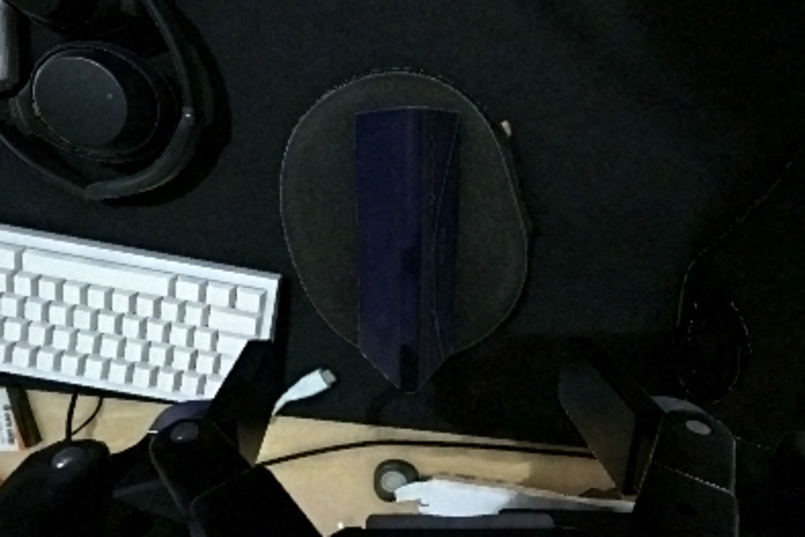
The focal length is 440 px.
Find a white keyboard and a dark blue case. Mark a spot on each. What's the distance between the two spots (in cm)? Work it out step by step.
White keyboard: at (60, 284), depth: about 34.3 cm
Dark blue case: at (391, 307), depth: about 25.9 cm
Offset in the image plane: about 25.8 cm
Depth offset = 34.3 - 25.9 = 8.4 cm
Straight-line distance = sqrt(offset in the image plane^2 + depth offset^2) = sqrt(25.8^2 + 8.4^2) = 27.1 cm
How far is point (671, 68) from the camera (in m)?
0.32
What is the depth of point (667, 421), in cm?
8.6
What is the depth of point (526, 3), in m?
0.31
